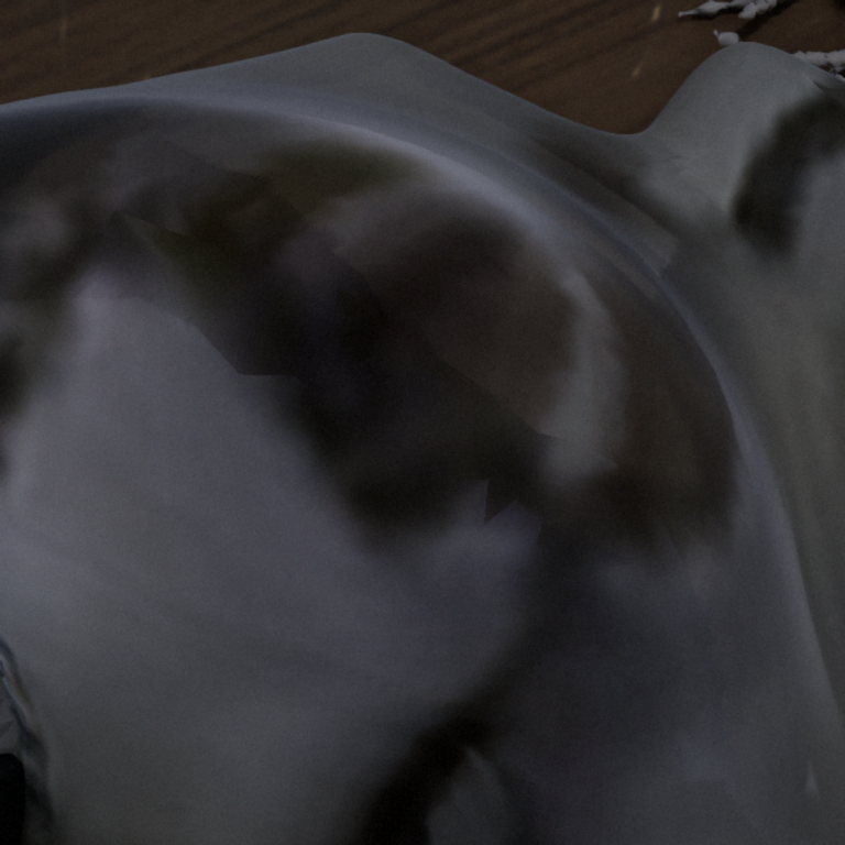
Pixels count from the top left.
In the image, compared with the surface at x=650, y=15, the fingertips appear lower.
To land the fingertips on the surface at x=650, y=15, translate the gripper 6.1 cm to the right, 11.2 cm up and 12.7 cm forward.
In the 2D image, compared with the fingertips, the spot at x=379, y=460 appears higher.
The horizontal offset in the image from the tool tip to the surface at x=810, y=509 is 5.9 cm to the right.
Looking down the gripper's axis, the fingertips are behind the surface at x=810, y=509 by 0.8 cm.
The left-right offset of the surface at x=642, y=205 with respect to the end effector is 3.9 cm to the right.
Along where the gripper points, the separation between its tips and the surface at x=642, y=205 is 4.0 cm.
